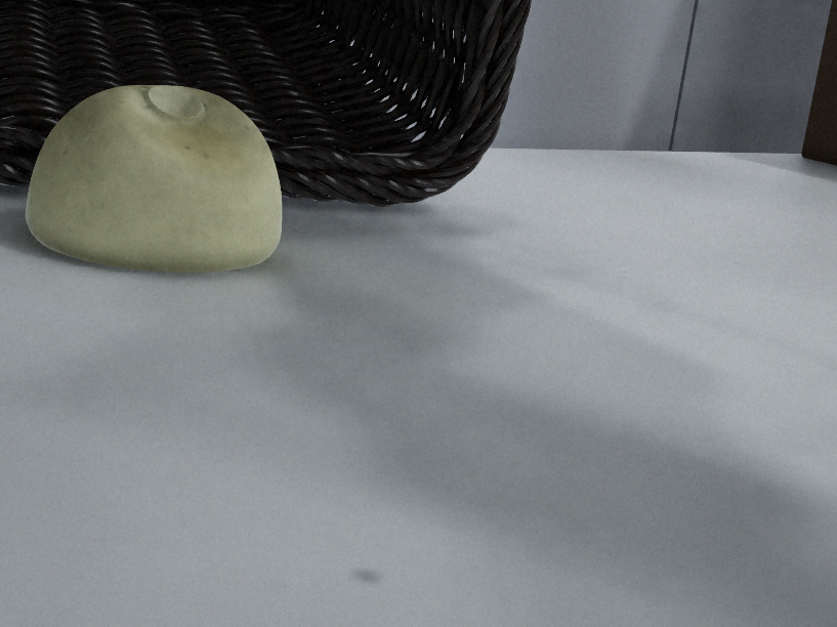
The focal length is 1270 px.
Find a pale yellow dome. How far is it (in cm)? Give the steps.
Location: (215, 198)
Opposite edges: (30, 178), (278, 178)
Size in pixels = 278 − 30 = 248 px
Real size ≈ 6.0 cm
Depth = focal length × real size / size in pixels = 1270 × 6.0 / 248 = 30.7 cm
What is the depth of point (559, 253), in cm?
38.2
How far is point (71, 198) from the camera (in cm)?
29.8
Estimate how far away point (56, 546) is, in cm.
16.3
